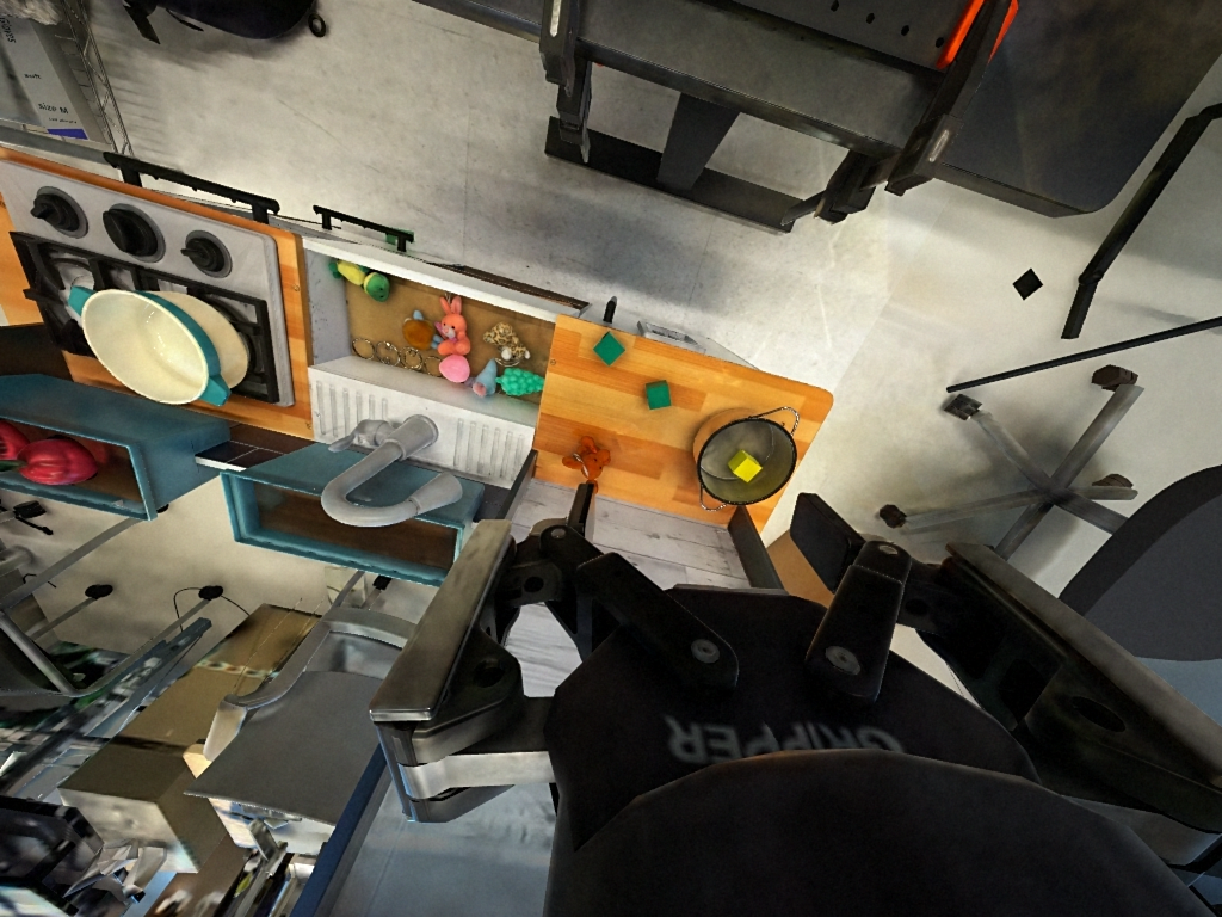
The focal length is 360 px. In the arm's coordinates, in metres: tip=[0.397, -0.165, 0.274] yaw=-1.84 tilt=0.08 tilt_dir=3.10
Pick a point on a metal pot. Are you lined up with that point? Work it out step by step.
Metal pot: pixel (734, 423)
Spot straight below the gripper: (645, 356)
Error right in the image ≈ 0.111 m
Error up in the image ≈ -0.069 m
Image right, in the arm's axes = (cos(yaw), sin(yaw)) = (cos(-1.84), sin(-1.84)) = (-0.266, -0.964)
Image up, in the arm's axes = (-sin(yaw), cos(yaw)) = (0.964, -0.266)
Move = error right × image right + error up × image up = 0.111 × (-0.266, -0.964) + (-0.069) × (0.964, -0.266) = (-0.096, -0.089) m
Target = tip + move = (0.397, -0.165) + (-0.096, -0.089) = (0.301, -0.254) m
Length of the move = √((-0.096)² + (-0.089)²) = 0.131 m
Lined up (within 0.02 m)? 0.131 ≥ 0.02, so no
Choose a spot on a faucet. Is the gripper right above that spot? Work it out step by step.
Faucet: pixel (450, 488)
Spot straight below the gripper: (645, 356)
Error right in the image ≈ -0.223 m
Error up in the image ≈ -0.125 m
Image right, in the arm's axes = (cos(yaw), sin(yaw)) = (cos(-1.84), sin(-1.84)) = (-0.266, -0.964)
Image up, in the arm's axes = (-sin(yaw), cos(yaw)) = (0.964, -0.266)
Move = error right × image right + error up × image up = -0.223 × (-0.266, -0.964) + (-0.125) × (0.964, -0.266) = (-0.061, 0.248) m
Target = tip + move = (0.397, -0.165) + (-0.061, 0.248) = (0.336, 0.083) m
Length of the move = √((-0.061)² + 0.248²) = 0.255 m
Lined up (within 0.02 m)? 0.255 ≥ 0.02, so no
